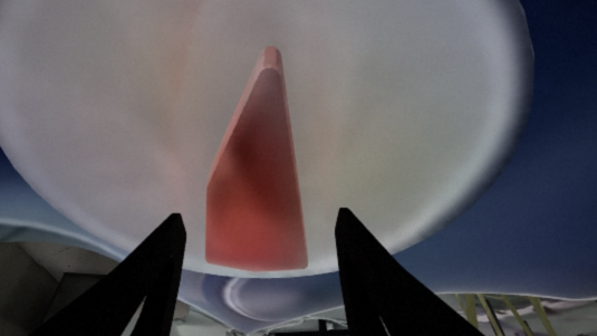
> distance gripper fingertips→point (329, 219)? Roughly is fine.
4 cm
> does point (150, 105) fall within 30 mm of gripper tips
no
